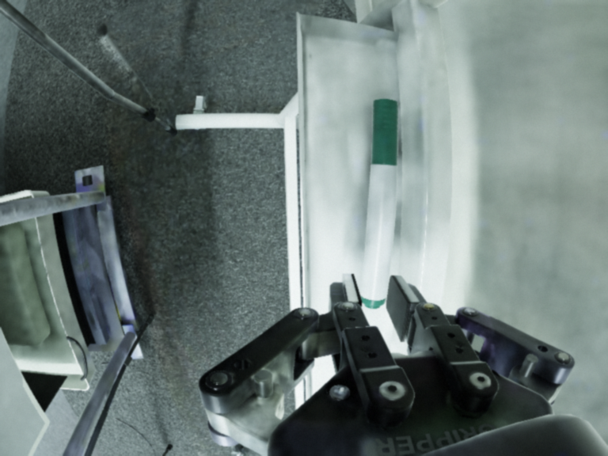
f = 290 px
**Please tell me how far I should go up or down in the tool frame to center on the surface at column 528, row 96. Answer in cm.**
19.4cm up

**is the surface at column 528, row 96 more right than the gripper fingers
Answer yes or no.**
yes

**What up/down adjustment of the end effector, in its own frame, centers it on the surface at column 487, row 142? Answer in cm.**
12.2cm up

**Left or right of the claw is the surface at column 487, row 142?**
right

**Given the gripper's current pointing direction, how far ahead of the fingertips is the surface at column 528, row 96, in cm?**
around 20.5cm

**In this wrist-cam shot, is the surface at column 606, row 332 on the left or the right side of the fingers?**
right

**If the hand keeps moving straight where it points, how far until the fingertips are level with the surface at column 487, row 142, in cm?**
around 29.3cm

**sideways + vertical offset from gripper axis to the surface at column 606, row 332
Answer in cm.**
34.4cm right, 10.3cm down

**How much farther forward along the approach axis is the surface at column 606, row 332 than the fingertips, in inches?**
around 1.2in

